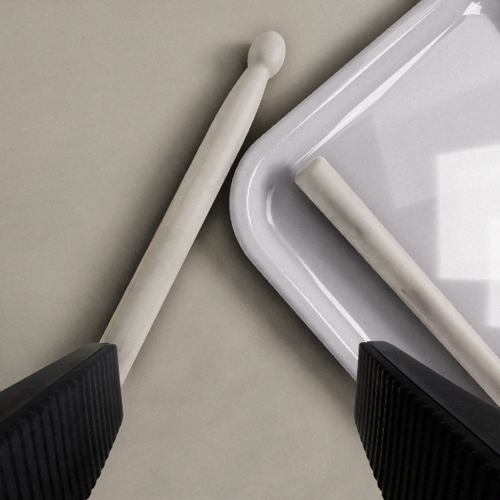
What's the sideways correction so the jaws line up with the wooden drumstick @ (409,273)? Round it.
Right by 7 cm.
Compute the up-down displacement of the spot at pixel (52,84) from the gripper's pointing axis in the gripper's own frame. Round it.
Up by 8 cm.
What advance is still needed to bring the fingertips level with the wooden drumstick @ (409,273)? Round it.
6 cm.
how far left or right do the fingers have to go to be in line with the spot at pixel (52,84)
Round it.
Left by 7 cm.
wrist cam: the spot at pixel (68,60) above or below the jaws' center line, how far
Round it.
Up by 9 cm.
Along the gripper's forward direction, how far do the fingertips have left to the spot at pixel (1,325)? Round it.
4 cm.
